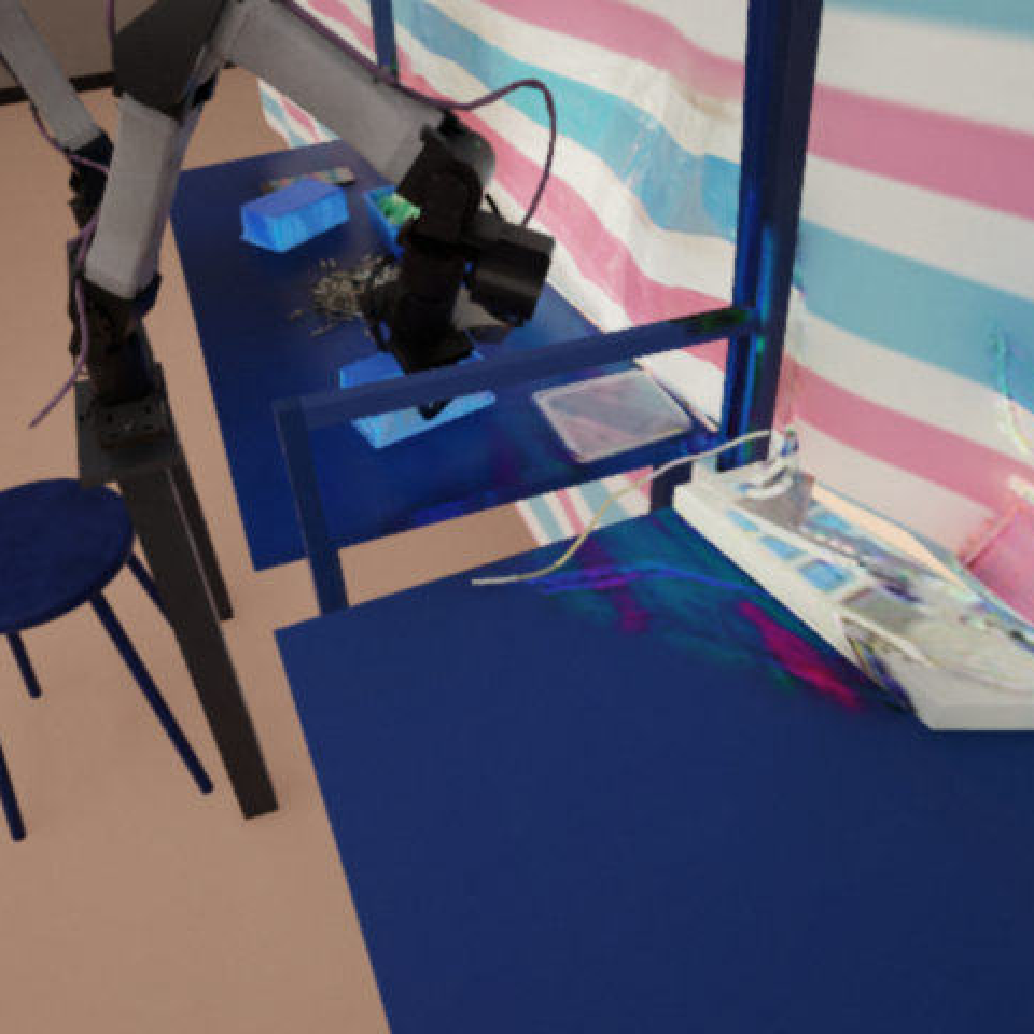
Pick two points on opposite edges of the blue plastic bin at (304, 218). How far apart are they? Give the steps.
Real span ≈ 16.9 cm
Opposite edges: (241, 237), (344, 193)
Apparent span = √((344 − 241)² + (237 − 193)²) = 112 px
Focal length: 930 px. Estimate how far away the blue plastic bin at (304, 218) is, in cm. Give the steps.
Distance from the camera = focal length × real span ÷ apparent span = 930 × 16.9 ÷ 112 = 140.3 cm
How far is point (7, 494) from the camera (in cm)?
143.2
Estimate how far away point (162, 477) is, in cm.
105.1
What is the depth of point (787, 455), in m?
0.723
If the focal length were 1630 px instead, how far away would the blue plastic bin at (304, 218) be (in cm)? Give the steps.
Distance from the camera = focal length × real span ÷ apparent span = 1630 × 16.9 ÷ 112 = 246.0 cm
